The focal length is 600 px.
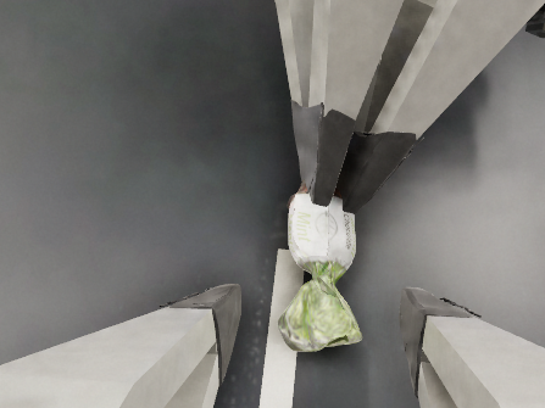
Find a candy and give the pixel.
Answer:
(315, 312)

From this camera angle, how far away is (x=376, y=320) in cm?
17.5

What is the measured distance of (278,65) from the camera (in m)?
0.211

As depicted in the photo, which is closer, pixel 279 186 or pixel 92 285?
pixel 92 285

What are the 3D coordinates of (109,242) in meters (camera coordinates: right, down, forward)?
(-0.046, 0.011, 0.171)

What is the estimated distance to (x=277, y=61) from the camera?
212 mm

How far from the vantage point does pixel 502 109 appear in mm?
222

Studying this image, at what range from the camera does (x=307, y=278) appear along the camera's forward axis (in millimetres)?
177

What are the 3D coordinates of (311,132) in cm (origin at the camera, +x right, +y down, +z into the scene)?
(1.1, -2.0, 16.6)

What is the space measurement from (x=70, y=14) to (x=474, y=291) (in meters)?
0.160

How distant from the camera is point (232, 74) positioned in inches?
8.10

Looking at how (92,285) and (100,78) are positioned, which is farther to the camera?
(100,78)

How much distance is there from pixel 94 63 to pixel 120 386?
13.5 centimetres

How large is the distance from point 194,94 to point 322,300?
0.267 feet

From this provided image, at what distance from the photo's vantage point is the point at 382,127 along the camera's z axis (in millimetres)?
168

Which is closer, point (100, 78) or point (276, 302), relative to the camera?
point (276, 302)

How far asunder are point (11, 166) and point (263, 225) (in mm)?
75

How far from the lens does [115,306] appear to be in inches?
6.44
